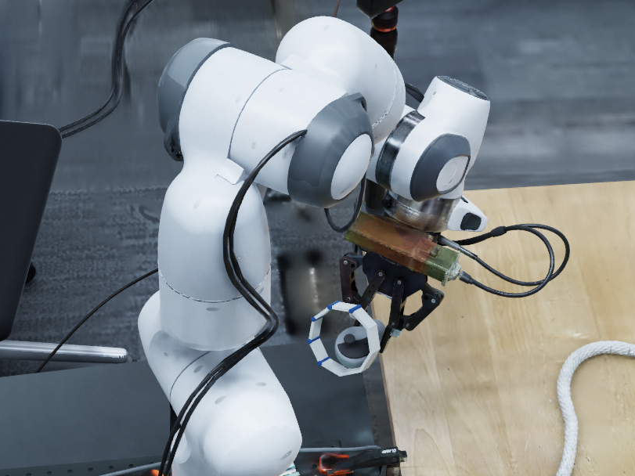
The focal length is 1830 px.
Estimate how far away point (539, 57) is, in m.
4.00
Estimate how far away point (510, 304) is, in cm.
253.9
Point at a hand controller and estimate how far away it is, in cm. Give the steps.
Location: (362, 347)
Edges: (338, 375), (351, 303)
Apparent size = √((351 - 338)² + (375 - 303)²) = 73 px
True size ≈ 9.1 cm
Distance = focal length × true size / apparent size = 1830 × 9.1 / 73 = 228.1 cm
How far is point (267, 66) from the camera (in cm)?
171.9
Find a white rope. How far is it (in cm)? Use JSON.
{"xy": [592, 350], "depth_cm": 247.5}
